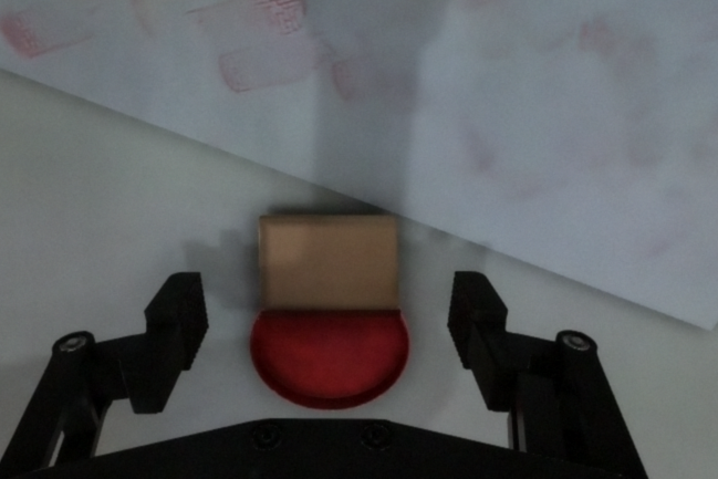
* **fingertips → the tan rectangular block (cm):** 2.0
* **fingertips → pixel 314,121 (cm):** 6.1
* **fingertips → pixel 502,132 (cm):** 8.3
